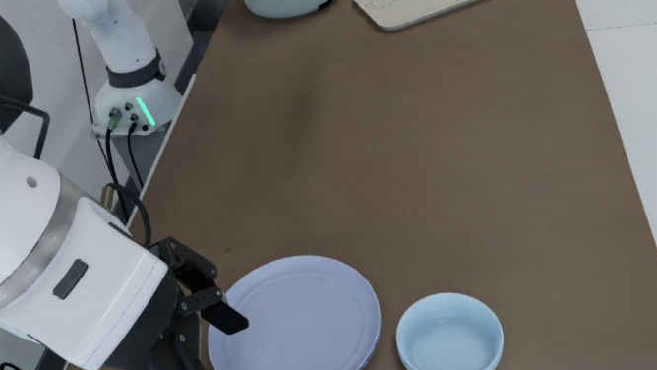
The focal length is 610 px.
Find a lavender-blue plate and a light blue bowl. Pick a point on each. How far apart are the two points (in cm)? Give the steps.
Lavender-blue plate: pixel (321, 325), depth: about 79.6 cm
Light blue bowl: pixel (459, 341), depth: about 74.0 cm
Gap across the image: about 16.8 cm
Depth gap = 79.6 - 74.0 = 5.6 cm
Distance = sqrt(gap across the image^2 + depth gap^2) = sqrt(16.8^2 + 5.6^2) = 17.7 cm
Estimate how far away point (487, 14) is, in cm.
126.6
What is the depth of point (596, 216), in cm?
84.9
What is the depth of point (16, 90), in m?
0.379
